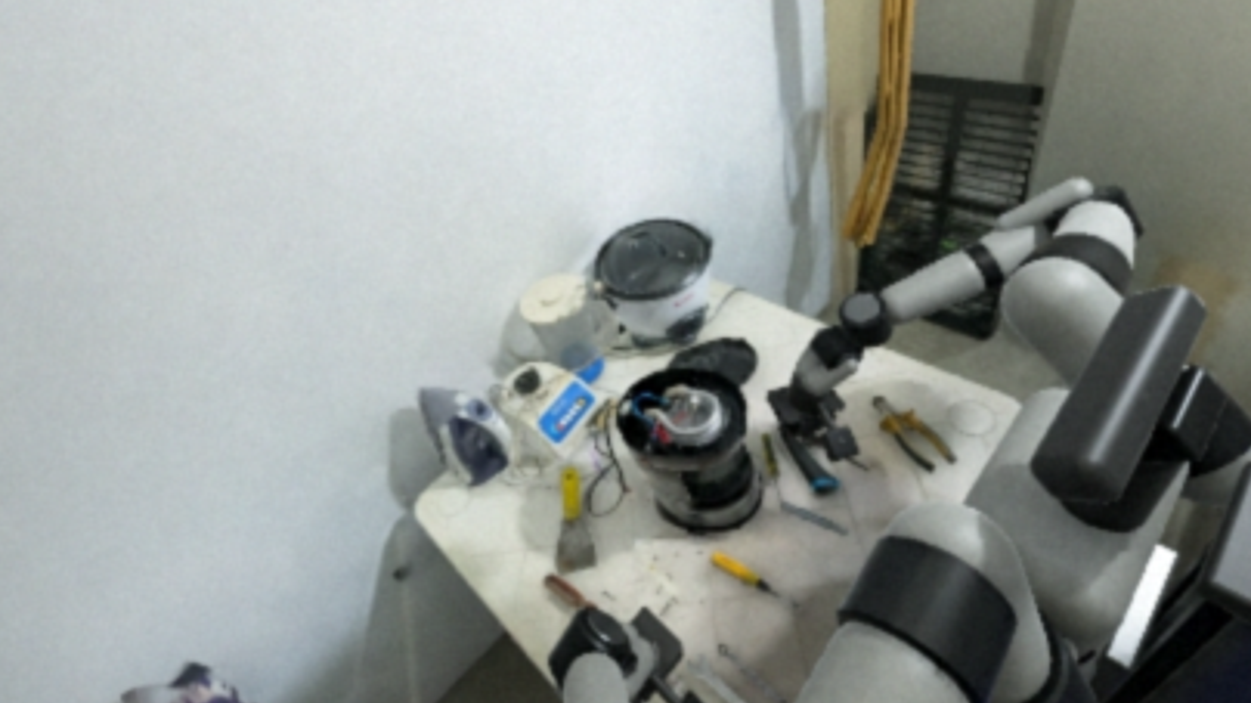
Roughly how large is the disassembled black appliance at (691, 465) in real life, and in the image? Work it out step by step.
Physical span ~ 28.0 cm
Edge pixels: (672, 368), (705, 535)
Span in the image = sqrt((705 - 672)**2 + (535 - 368)**2) = 170 px
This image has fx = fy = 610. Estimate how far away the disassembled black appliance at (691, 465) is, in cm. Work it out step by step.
Depth = focal length * physical span / span in the image = 610 * 28.0 / 170 = 100.5 cm
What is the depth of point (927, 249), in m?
2.02
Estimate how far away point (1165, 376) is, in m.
0.37
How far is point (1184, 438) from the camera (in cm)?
35.1
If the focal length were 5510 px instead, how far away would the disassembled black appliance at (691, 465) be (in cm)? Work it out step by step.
Depth = focal length * physical span / span in the image = 5510 * 28.0 / 170 = 907.5 cm
